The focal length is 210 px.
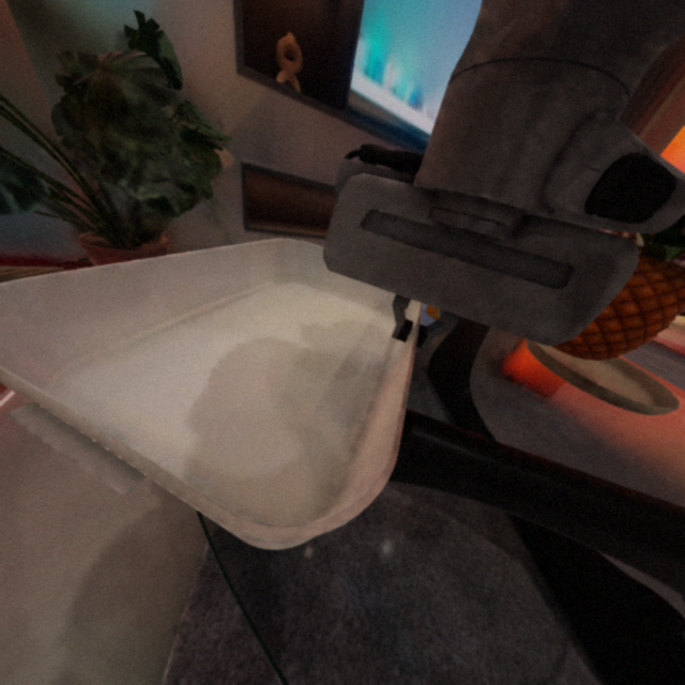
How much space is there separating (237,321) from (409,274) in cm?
21.6

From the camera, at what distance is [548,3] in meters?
0.083

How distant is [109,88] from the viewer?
1.213 feet

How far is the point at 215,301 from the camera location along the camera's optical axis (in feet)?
0.929

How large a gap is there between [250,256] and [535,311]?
1.094 ft

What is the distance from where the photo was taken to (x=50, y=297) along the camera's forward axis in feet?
0.497

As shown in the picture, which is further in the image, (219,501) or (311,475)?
(311,475)

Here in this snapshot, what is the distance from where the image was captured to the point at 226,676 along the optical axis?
0.285 m

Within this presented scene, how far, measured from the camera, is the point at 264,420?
17.5 centimetres

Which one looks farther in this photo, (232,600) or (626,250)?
(232,600)

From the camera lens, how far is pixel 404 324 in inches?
8.06

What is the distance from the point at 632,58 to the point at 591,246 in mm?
73

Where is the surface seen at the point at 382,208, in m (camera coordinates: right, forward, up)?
(0.029, 0.154, 0.096)

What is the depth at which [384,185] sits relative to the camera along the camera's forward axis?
0.483 ft

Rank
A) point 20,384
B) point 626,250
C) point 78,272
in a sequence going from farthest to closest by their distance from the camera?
point 78,272 → point 626,250 → point 20,384

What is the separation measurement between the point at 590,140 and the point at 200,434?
0.271 metres

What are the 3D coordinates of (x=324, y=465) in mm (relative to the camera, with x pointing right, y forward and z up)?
(-13, 157, -89)
